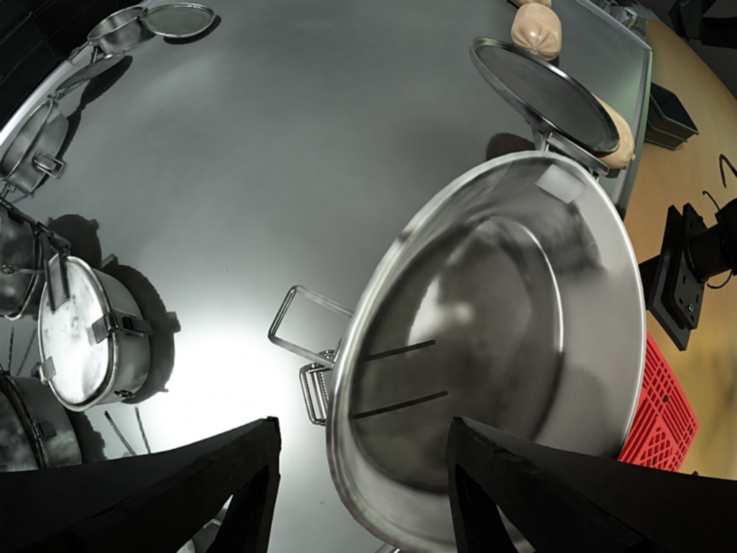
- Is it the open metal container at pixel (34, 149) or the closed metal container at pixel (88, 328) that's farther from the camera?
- The open metal container
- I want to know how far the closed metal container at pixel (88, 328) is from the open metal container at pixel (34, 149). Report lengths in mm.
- 373 mm
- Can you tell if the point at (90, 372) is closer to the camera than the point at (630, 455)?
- Yep
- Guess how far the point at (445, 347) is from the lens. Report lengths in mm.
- 151 mm
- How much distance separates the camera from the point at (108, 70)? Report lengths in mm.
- 382 mm
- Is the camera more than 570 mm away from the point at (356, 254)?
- Nope
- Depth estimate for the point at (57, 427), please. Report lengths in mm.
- 210 mm
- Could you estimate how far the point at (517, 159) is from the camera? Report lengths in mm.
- 112 mm
